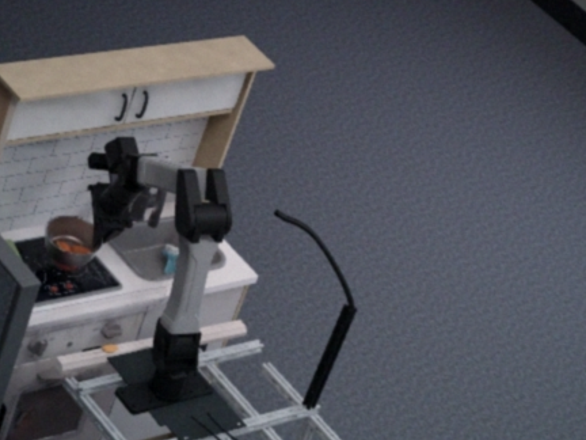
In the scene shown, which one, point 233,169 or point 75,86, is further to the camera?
point 233,169

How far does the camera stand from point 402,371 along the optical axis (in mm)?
5583

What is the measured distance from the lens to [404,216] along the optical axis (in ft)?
20.368

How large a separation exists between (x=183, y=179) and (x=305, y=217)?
2.084 meters

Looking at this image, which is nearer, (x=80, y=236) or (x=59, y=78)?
(x=59, y=78)

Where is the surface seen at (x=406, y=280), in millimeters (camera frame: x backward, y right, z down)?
(-5938, 314, 168)

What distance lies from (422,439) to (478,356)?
1.484 feet

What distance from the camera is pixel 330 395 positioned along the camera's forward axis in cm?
539.7

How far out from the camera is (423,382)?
5.575 m

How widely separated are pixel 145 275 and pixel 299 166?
1.861 metres

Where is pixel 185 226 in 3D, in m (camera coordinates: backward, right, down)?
(-3.963, -0.200, 0.011)

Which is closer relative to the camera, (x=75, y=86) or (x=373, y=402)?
(x=75, y=86)

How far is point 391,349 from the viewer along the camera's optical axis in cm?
564.6

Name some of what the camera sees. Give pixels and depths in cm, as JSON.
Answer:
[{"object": "metal container", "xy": [75, 234], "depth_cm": 438.6}]

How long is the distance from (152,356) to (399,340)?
1.697 metres

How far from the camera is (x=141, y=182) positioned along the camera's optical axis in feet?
13.557

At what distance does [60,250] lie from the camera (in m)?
4.281

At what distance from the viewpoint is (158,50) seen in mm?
4326
